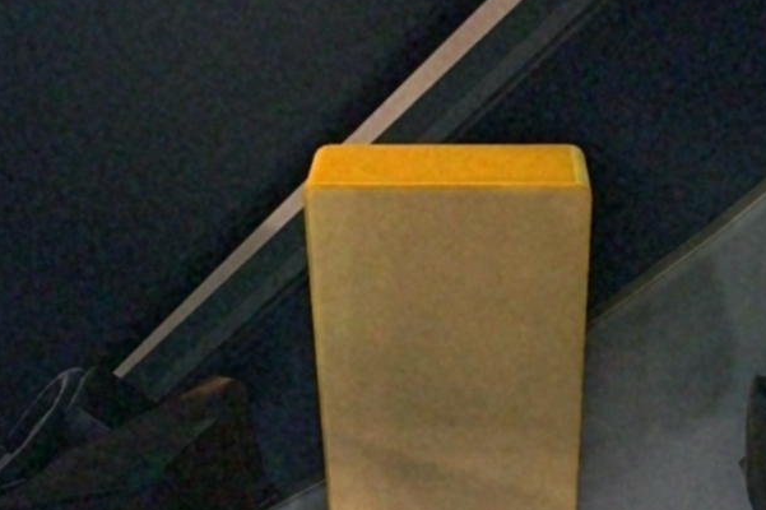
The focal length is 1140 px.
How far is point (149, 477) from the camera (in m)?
0.103
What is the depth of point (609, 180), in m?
0.126
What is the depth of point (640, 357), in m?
0.136
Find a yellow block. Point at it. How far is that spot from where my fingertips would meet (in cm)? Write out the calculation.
Where the fingertips would meet: pixel (507, 437), depth ≈ 13.3 cm
Yellow block: pixel (442, 388), depth ≈ 12.5 cm
Forward = object depth − fingertip depth = 12.5 − 13.3 = -0.8 cm
Right of the fingertips ≈ -0.7 cm
Down from the fingertips ≈ -0.7 cm
Distance = √(forward² + right² + down²) = √((-0.8)² + (-0.7)² + (-0.7)²) = 1.3 cm
